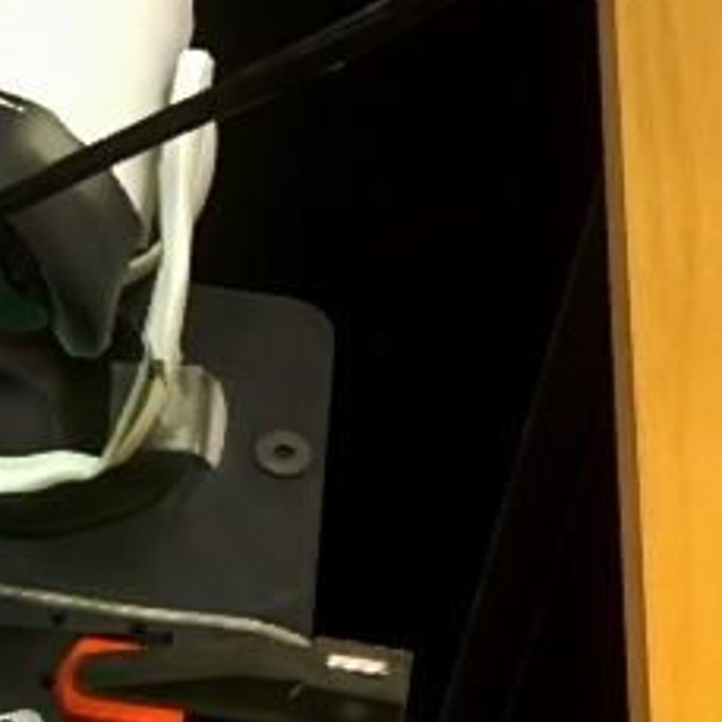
| camera-to-pixel [411, 279] distance | 154.5 centimeters |
| pixel [446, 301] depth estimate | 156.1 centimeters |
| pixel [502, 613]/pixel [111, 231] closer to camera | pixel [111, 231] |
